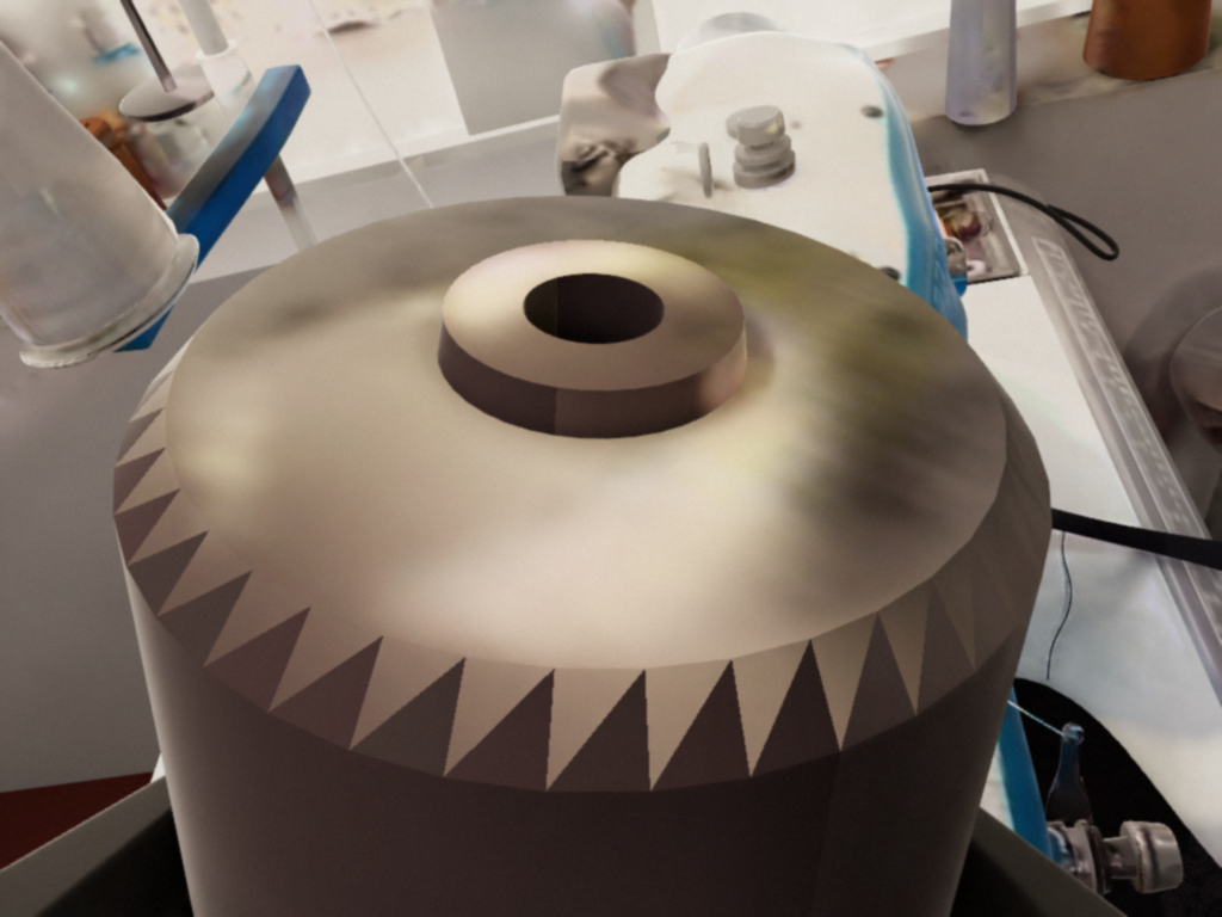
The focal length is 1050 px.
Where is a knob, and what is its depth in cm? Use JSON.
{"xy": [1148, 850], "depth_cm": 22.0}
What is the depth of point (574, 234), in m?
0.082
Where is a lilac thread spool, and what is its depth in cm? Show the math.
Position in the image: (993, 47)
Edge pixels: (947, 62), (1016, 62)
Apparent span = 1016 − 947 = 69 px
True span ≈ 4.8 cm
Depth = focal length × true span ÷ apparent span = 1050 × 4.8 ÷ 69 = 73.0 cm
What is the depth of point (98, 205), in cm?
43.6
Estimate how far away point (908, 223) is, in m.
0.366
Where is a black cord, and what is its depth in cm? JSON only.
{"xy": [1172, 547], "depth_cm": 48.7}
